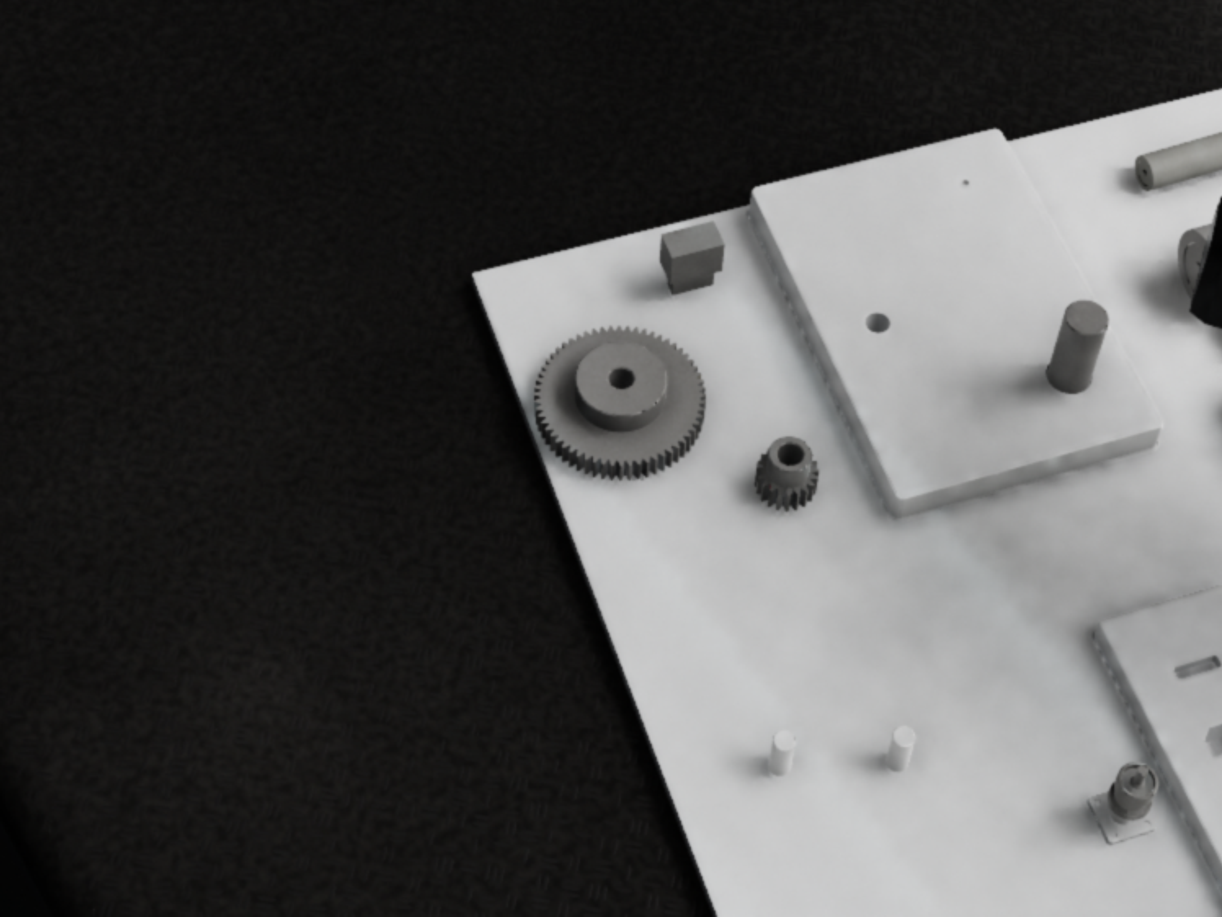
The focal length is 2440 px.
Prompt: What does the grey round disc at column 637, row 407 measure across (cm)?
Response: 6.2 cm.

Prompt: How far from the camera would you say the small grey block at column 678, row 247 is (cm)?
Response: 90.6 cm.

Prompt: What is the Euclidean distance between the small grey block at column 678, row 247 and the small grey gear at column 794, row 476 (cm)?
Response: 10.4 cm.

Prompt: How far is the slim grey cylinder at column 1208, row 161 from where the picture was taken (cm)?
Response: 96.3 cm.

